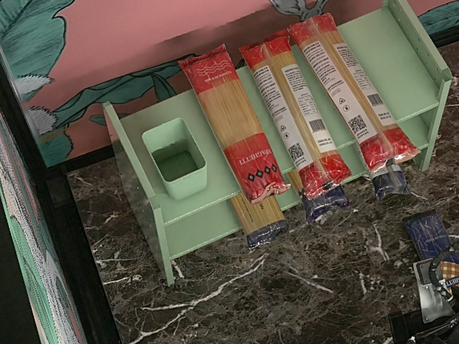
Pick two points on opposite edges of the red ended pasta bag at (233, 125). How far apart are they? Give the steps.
Real span: about 7.3 cm
Edge pixels: (214, 135), (256, 115)
Apparent span = sqrt((256 - 214)^2 + (135 - 115)^2) = 47 px
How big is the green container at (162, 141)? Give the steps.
Real span: about 12.1 cm
Edge pixels: (161, 124), (195, 192)
Apparent span = sqrt((195 - 161)^2 + (192 - 124)^2) = 76 px
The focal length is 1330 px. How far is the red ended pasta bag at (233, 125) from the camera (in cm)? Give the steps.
Depth = focal length * real span / apparent span = 1330 * 7.3 / 47 = 206.6 cm
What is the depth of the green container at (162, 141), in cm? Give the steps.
Depth = focal length * real span / apparent span = 1330 * 12.1 / 76 = 211.8 cm
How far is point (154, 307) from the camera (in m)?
2.27
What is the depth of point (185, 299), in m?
2.27
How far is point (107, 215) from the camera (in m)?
2.34
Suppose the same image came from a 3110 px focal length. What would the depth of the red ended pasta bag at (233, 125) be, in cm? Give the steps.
Depth = focal length * real span / apparent span = 3110 * 7.3 / 47 = 483.0 cm
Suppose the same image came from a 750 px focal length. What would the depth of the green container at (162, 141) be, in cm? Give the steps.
Depth = focal length * real span / apparent span = 750 * 12.1 / 76 = 119.4 cm
